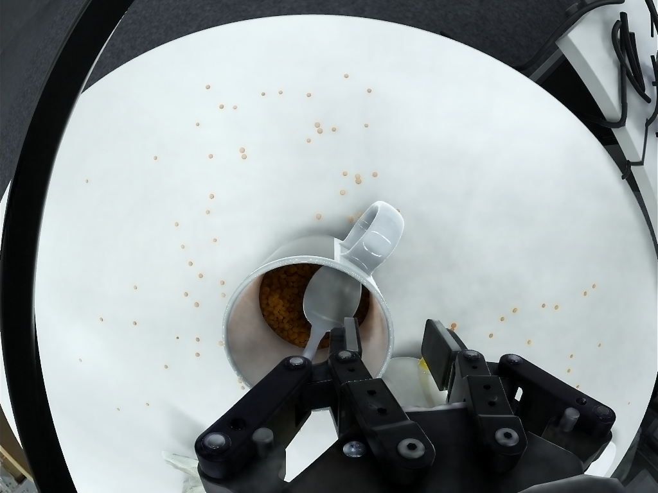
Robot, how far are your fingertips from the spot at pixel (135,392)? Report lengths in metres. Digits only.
0.292

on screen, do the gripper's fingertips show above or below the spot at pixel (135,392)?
above

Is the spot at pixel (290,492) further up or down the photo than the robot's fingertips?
down

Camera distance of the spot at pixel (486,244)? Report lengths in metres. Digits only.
0.243

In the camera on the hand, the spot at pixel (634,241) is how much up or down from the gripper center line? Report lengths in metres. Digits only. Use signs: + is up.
0.037

